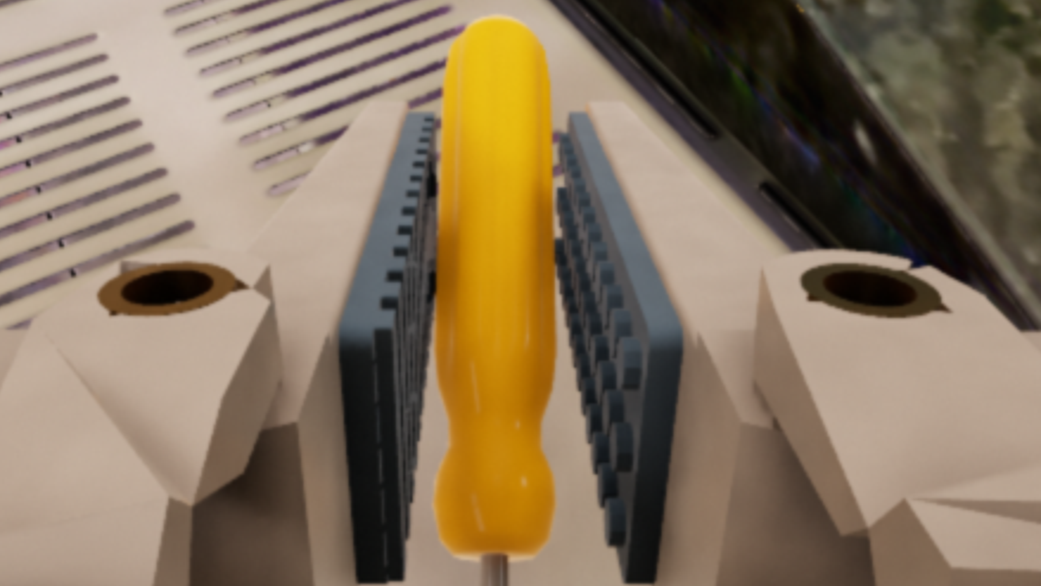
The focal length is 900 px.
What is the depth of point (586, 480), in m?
0.141
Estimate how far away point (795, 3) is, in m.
0.308
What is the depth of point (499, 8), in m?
0.204
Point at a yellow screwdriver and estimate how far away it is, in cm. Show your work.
Position in the image: (508, 487)
Endpoints: (434, 506), (557, 506)
Size in the image = 557 - 434 = 123 px
Actual size ~ 1.2 cm
Distance = focal length * actual size / size in the image = 900 * 1.2 / 123 = 8.8 cm
